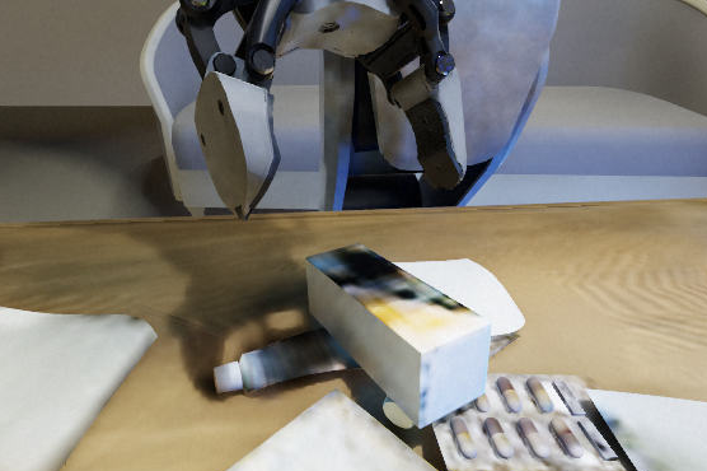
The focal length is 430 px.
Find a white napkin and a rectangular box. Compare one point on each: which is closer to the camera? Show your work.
White napkin: at (32, 364), depth ≈ 25.4 cm
Rectangular box: at (375, 304), depth ≈ 21.3 cm
Comparison: 21.3 < 25.4
Closer: rectangular box
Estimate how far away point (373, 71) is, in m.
0.202
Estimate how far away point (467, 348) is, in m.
0.189
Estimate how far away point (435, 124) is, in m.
0.187
